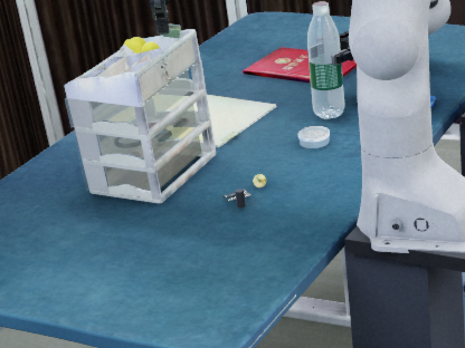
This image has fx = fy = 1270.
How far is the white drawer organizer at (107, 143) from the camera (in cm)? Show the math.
Actual size ~ 27.0 cm
Opposite edges: (127, 54), (158, 202)
Size in the image = sqrt((158 - 127)**2 + (202 - 54)**2) = 151 px
Depth = focal length * actual size / size in the image = 1270 * 27.0 / 151 = 227.1 cm
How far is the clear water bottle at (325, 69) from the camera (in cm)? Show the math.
Actual size ~ 20.2 cm
Opposite edges: (320, 15), (330, 118)
Size in the image = sqrt((330 - 320)**2 + (118 - 15)**2) = 103 px
Depth = focal length * actual size / size in the image = 1270 * 20.2 / 103 = 249.1 cm
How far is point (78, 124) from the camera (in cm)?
216.6
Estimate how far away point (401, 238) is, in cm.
193.9
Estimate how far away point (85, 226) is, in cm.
211.4
